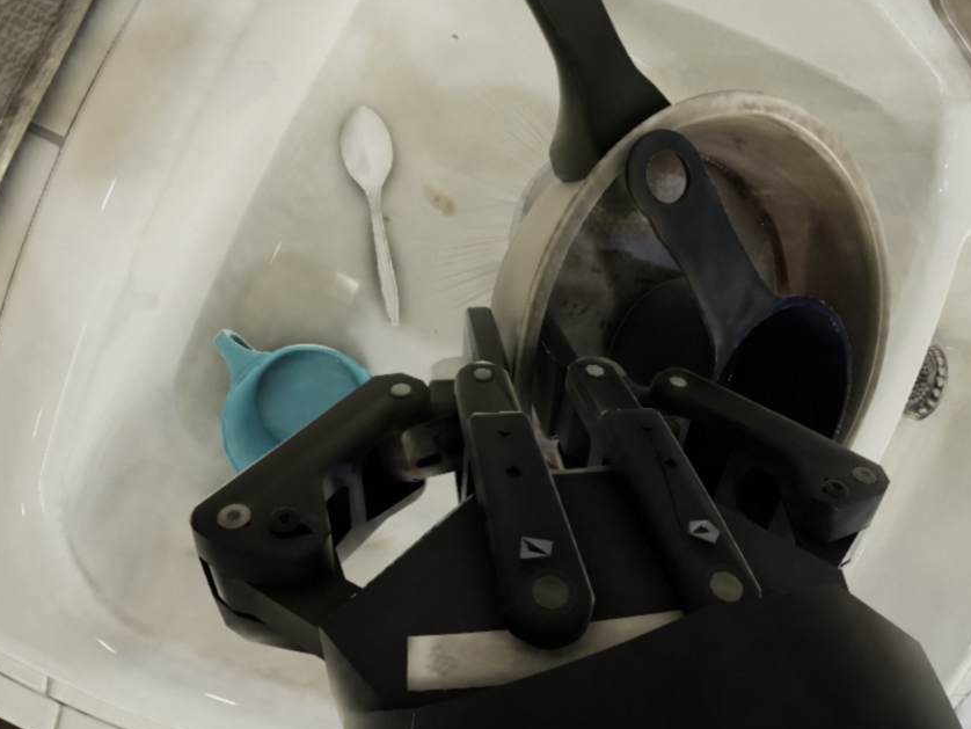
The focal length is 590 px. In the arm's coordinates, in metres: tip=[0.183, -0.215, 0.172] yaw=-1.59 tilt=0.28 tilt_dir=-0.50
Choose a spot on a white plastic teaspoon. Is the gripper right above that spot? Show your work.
White plastic teaspoon: at (362, 140)
Going straight down, the gripper lands at: (403, 273)
Offset right in the picture ≈ -0.028 m
Offset up in the picture ≈ 0.085 m
Picture right, in the arm's axes = (cos(yaw), sin(yaw)) = (cos(-1.59), sin(-1.59)) = (-0.019, -1.000)
Picture up, in the arm's axes = (-sin(yaw), cos(yaw)) = (1.000, -0.019)
Move = offset right × picture right + offset up × picture up = -0.028 × (-0.019, -1.000) + 0.085 × (1.000, -0.019) = (0.086, 0.026) m
New position = tip + move = (0.183, -0.215) + (0.086, 0.026) = (0.269, -0.189) m
Distance to move = √(0.086² + 0.026²) = 0.090 m
Lined up (within 0.02 m)? 0.090 ≥ 0.02, so no
